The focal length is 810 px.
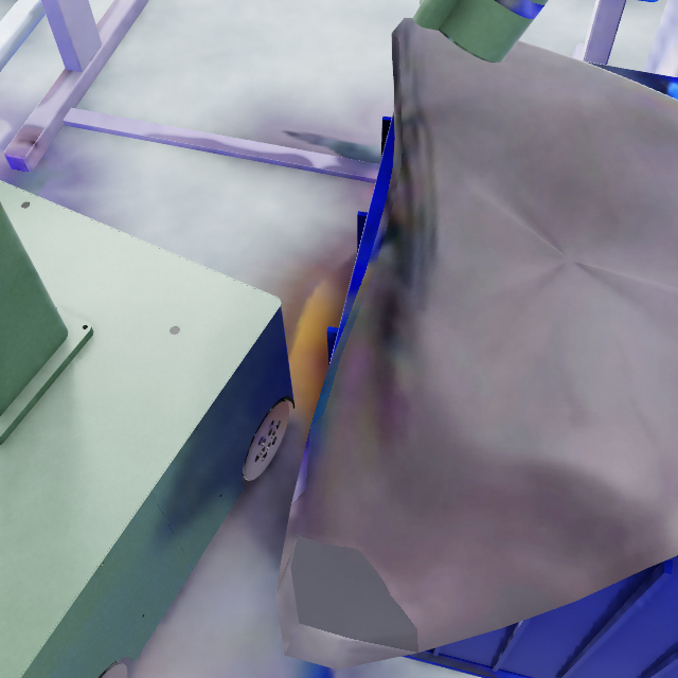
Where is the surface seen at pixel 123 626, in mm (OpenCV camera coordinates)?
(-250, 334, 940)

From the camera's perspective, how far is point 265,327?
981 mm

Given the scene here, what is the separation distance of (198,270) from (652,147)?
0.550 metres

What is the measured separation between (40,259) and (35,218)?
73mm

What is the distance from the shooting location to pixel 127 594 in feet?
3.003

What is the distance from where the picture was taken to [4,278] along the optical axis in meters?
0.824

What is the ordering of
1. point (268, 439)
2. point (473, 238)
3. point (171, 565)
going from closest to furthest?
point (473, 238), point (171, 565), point (268, 439)

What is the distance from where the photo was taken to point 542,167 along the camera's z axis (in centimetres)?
81.5

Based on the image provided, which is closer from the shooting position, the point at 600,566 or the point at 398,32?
the point at 600,566

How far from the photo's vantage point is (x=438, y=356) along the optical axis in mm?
712

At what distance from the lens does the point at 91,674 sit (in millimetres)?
910

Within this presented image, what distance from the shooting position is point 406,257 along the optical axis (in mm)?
769

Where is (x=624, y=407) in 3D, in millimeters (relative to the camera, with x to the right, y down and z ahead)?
(236, 57, 670)

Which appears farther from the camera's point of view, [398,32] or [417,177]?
[398,32]

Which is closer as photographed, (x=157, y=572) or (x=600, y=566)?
(x=600, y=566)

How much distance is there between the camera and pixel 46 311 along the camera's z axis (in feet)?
2.974

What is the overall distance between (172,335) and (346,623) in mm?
466

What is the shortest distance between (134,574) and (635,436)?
565 mm

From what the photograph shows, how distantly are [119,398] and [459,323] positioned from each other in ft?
1.385

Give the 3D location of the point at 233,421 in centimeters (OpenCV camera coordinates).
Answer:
(-13.1, 10.2, 100.6)

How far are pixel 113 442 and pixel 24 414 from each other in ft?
0.364

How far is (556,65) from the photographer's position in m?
0.908

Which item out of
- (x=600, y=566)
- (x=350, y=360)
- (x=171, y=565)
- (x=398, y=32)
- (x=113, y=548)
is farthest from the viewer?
(x=171, y=565)
